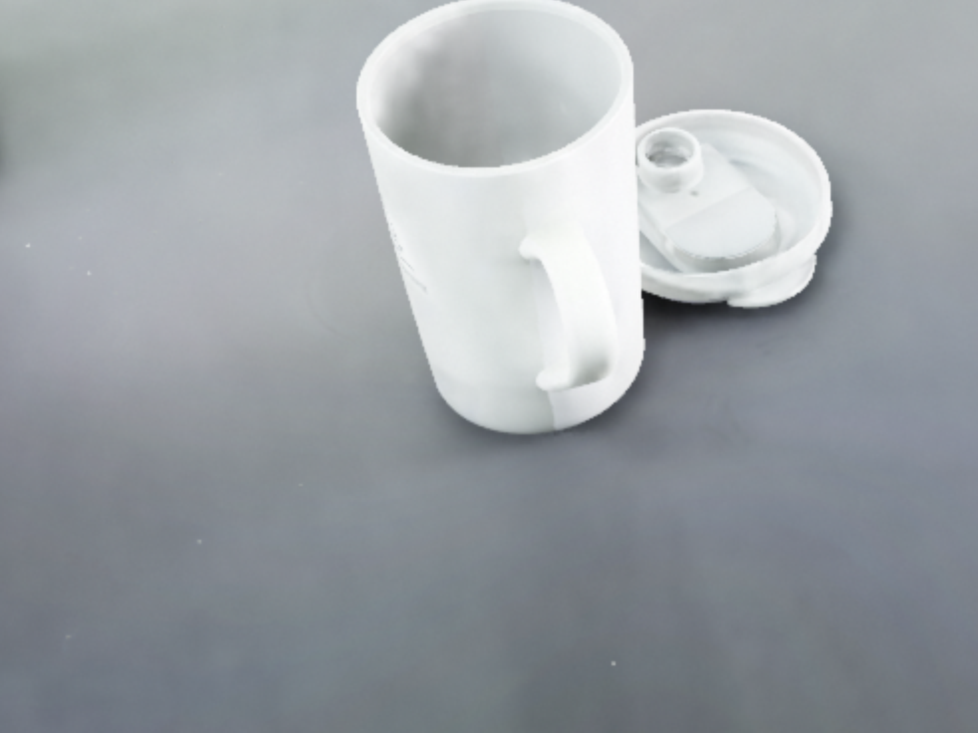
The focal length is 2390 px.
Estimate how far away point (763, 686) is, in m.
0.71
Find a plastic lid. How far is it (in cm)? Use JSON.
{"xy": [733, 245], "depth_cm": 84.1}
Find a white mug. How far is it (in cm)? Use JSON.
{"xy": [483, 202], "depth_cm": 70.9}
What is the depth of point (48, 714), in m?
0.72
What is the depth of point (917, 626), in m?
0.73
